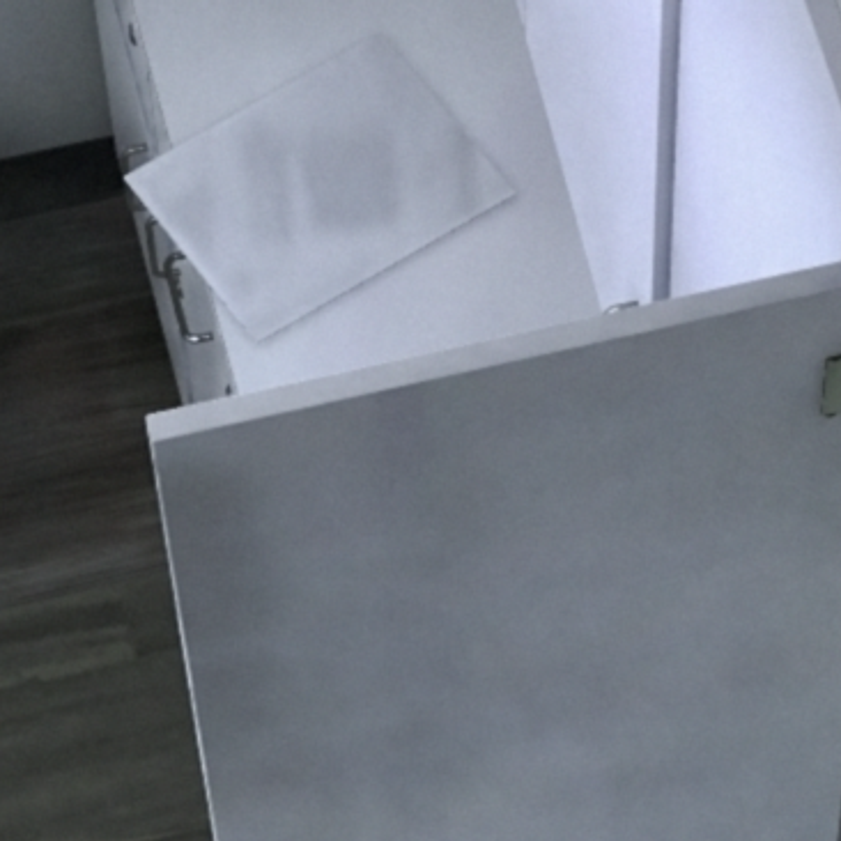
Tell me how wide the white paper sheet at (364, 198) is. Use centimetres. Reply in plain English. I'd estimate 30 cm.
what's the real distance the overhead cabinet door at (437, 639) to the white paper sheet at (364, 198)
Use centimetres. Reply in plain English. It comes to 157 cm.
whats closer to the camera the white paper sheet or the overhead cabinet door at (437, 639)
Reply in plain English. It looks like the overhead cabinet door is nearer.
